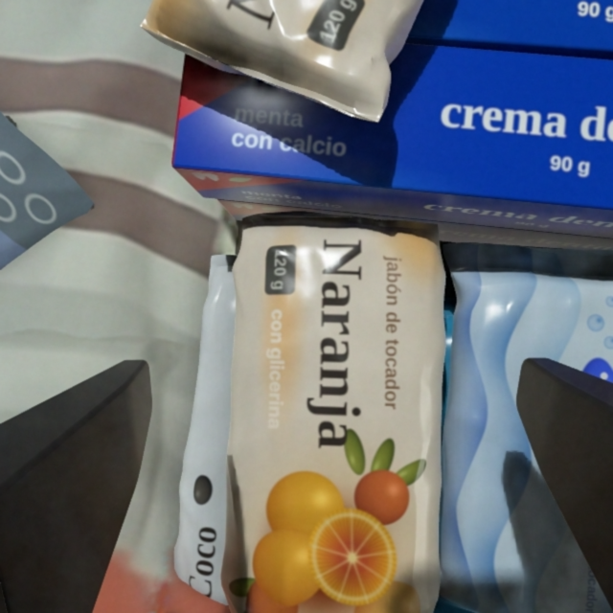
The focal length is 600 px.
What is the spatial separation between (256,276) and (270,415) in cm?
3.6

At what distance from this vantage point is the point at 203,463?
0.179 metres

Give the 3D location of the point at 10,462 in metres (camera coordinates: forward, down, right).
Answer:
(0.066, 0.017, -0.033)

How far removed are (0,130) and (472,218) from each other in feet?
0.473

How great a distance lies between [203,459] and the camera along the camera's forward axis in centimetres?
17.9

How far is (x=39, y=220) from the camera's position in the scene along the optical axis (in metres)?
0.198

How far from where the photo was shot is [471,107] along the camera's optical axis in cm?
14.1

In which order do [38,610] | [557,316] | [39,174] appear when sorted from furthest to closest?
[39,174]
[557,316]
[38,610]

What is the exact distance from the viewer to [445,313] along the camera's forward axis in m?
0.194

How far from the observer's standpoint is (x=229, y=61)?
131 millimetres

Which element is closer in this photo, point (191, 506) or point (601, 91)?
point (601, 91)

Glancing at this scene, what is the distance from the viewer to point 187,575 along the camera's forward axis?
0.180 m

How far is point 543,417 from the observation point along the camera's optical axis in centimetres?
10.2

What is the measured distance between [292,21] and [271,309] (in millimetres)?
67

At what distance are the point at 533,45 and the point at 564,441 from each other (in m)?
0.095

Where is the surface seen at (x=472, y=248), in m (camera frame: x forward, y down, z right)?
(0.171, -0.016, 0.047)

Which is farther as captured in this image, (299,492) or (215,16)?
(299,492)
